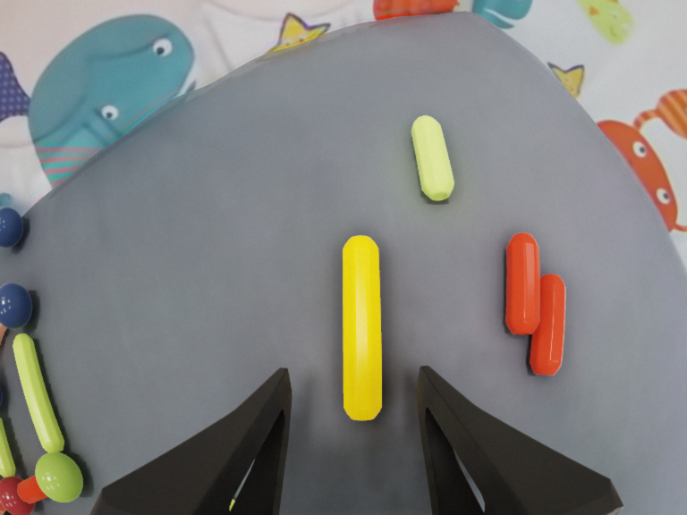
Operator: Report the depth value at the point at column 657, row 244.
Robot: It's 16.6cm away.
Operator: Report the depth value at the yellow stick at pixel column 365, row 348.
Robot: It's 13.7cm away.
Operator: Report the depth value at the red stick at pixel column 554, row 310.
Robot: It's 13.8cm away.
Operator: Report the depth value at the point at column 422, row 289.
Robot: It's 16.2cm away.
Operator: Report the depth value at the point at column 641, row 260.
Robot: It's 16.2cm away.
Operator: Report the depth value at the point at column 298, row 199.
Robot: It's 17.9cm away.
